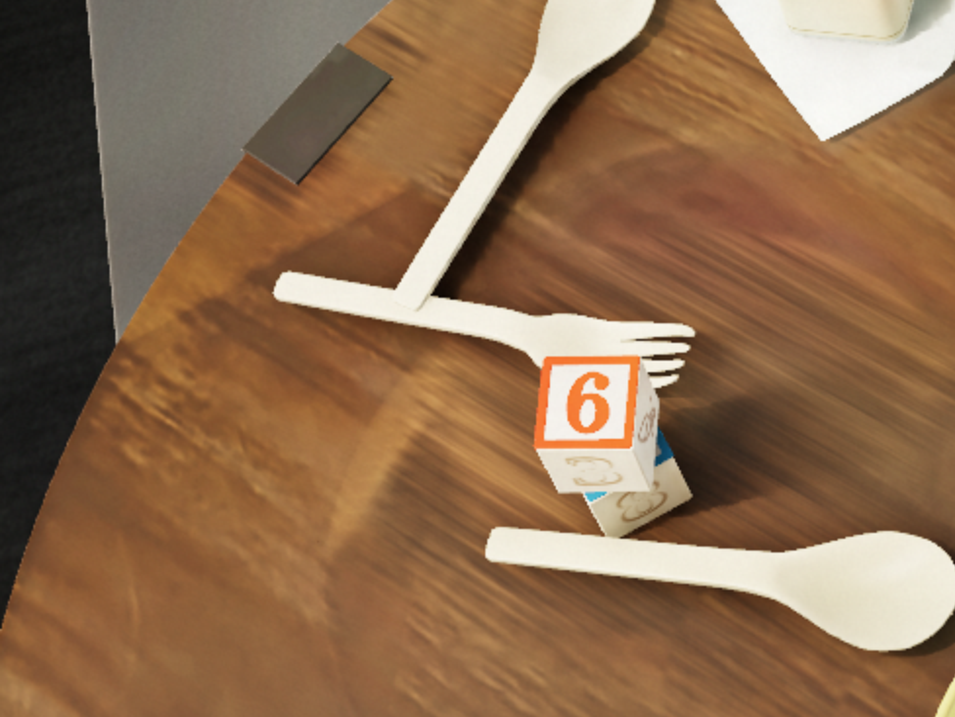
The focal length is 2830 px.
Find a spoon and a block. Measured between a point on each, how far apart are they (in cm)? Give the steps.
Spoon: pixel (899, 606), depth ~ 81.9 cm
Block: pixel (590, 408), depth ~ 80.9 cm
Offset across the image ~ 10.7 cm
Depth offset = 81.9 - 80.9 = 1.0 cm
Distance = sqrt(offset across the image**2 + depth offset**2) = sqrt(10.7**2 + 1.0**2) = 10.7 cm
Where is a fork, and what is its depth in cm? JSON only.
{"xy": [529, 328], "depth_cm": 88.8}
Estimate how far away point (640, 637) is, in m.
0.836
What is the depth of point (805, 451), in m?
0.855
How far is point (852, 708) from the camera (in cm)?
80.9
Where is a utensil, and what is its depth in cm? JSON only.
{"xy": [586, 10], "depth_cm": 95.6}
